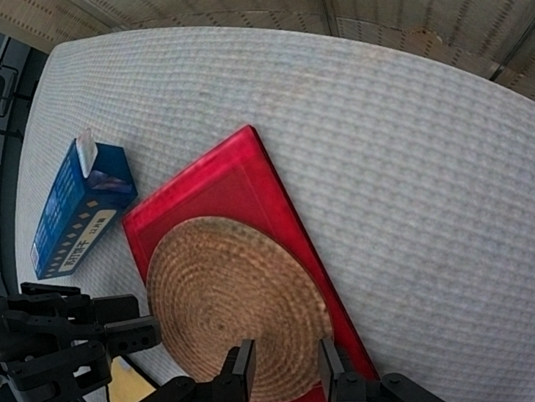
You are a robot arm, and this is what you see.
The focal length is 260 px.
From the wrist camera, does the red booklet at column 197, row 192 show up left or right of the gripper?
Left
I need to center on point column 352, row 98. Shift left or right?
Right
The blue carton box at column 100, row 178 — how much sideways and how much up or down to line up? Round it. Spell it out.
Left fourteen centimetres; up ten centimetres
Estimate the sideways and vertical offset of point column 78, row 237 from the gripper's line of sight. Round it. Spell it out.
Left twenty-one centimetres; up five centimetres
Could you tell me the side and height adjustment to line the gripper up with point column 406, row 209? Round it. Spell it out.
Right seven centimetres; up eight centimetres
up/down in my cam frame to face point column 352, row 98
Up
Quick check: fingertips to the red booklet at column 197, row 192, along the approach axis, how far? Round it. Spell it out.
Five centimetres
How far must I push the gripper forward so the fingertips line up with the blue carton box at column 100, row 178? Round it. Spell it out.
Four centimetres
